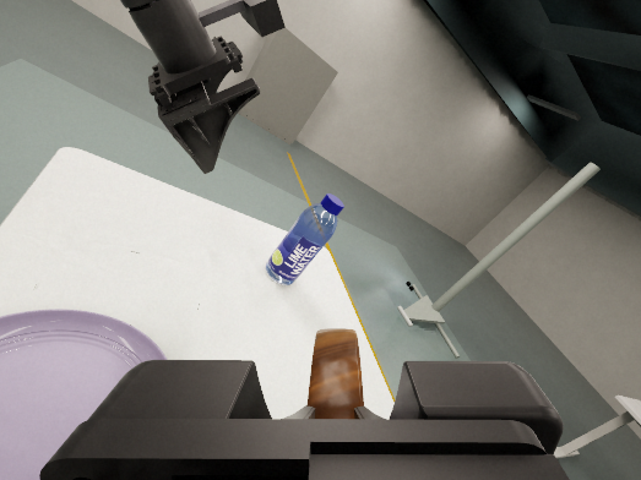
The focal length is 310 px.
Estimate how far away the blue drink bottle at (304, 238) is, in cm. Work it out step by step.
Real size ≈ 20.7 cm
Opposite edges: (274, 280), (336, 197)
Apparent size = √((336 − 274)² + (280 − 197)²) = 104 px
Depth = focal length × real size ÷ apparent size = 310 × 20.7 ÷ 104 = 61.7 cm
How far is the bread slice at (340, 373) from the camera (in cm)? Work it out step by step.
Real size ≈ 2.3 cm
Opposite edges: (310, 373), (361, 373)
Apparent size = 361 − 310 = 51 px
Depth = focal length × real size ÷ apparent size = 310 × 2.3 ÷ 51 = 14.0 cm
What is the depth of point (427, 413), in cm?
4.2
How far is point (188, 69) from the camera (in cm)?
31.1
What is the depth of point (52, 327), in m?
0.325
